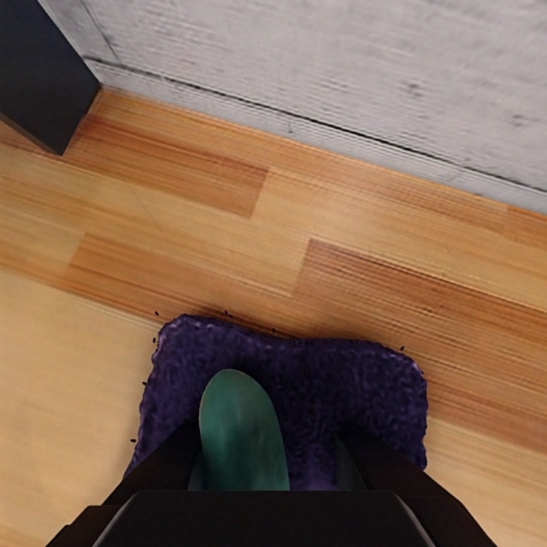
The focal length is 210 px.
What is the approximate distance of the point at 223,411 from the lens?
0.190 ft

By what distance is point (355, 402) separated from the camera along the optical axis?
0.077m

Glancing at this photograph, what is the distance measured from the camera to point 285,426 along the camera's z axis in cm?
7.5

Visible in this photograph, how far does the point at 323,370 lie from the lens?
7.9cm

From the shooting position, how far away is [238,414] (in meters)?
0.058

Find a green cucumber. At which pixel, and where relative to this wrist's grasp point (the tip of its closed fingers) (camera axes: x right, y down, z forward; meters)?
[230,462], offset (-0.011, -0.018, -0.025)

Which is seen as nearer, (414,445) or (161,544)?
(161,544)

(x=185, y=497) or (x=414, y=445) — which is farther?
(x=414, y=445)

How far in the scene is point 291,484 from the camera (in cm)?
7.4

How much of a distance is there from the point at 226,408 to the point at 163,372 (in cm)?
3.5

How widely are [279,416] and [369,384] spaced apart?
3.6 cm

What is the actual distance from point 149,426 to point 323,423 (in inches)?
2.47

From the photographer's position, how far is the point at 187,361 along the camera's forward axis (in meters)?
0.080

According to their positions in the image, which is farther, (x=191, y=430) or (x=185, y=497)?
(x=191, y=430)

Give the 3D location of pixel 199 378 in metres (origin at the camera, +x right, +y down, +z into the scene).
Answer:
(-0.028, 0.039, 0.078)

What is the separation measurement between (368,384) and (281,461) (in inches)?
1.57

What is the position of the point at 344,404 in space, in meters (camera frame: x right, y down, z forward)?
(0.026, 0.048, 0.077)

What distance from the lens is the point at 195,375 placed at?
0.260 ft
